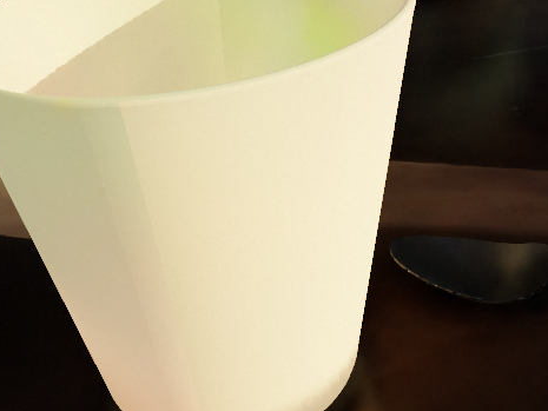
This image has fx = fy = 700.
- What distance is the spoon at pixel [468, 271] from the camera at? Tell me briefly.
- 0.183 metres or so.
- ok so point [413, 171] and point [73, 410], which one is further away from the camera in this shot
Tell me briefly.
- It's point [413, 171].
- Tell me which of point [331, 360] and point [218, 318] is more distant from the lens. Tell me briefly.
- Farther: point [331, 360]
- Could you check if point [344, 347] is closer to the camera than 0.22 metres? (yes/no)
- yes
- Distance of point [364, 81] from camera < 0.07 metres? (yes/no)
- no
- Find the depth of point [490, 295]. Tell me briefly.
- Roughly 0.177 metres from the viewpoint.
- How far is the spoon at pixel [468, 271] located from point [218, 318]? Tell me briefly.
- My estimate is 0.088 metres.
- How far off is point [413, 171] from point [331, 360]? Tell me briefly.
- About 0.103 metres.
